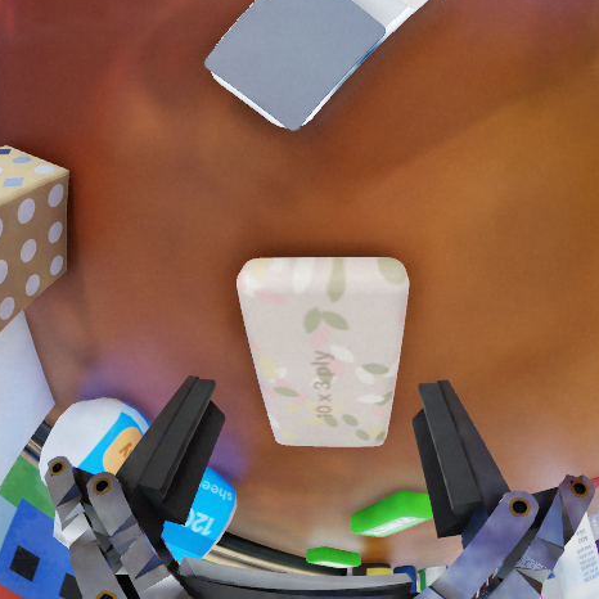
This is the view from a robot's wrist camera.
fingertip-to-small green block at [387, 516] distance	18 cm
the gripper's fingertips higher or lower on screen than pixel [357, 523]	higher
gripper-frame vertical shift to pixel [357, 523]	down: 20 cm
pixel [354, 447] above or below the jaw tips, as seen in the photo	below
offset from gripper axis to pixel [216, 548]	left: 15 cm and down: 33 cm
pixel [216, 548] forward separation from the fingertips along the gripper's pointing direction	4 cm
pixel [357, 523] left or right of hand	right
